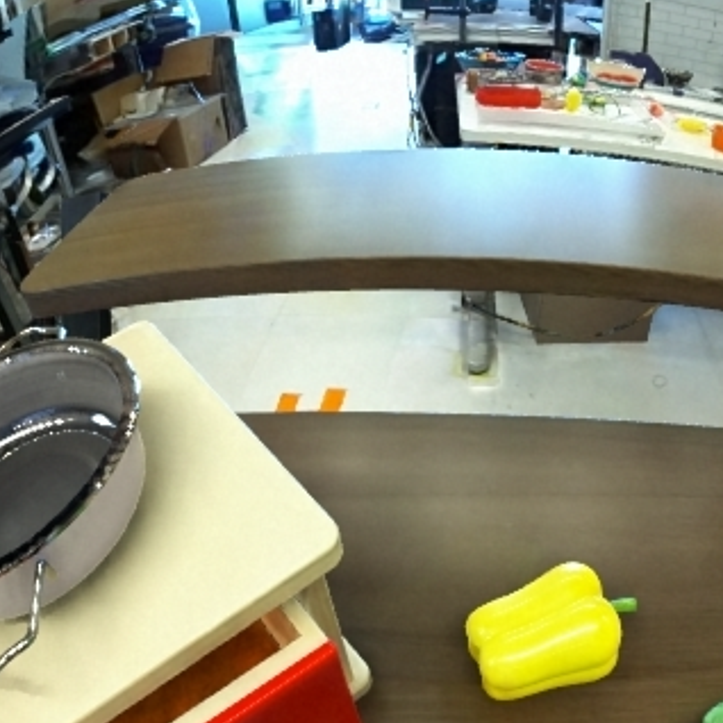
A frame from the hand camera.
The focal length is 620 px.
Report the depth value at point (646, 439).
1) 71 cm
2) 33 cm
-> 2
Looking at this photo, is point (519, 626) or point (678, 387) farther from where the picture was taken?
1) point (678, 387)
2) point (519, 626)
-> 1
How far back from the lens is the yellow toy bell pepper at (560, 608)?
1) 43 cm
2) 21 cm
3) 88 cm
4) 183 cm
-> 2
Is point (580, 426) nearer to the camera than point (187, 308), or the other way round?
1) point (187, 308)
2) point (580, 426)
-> 2
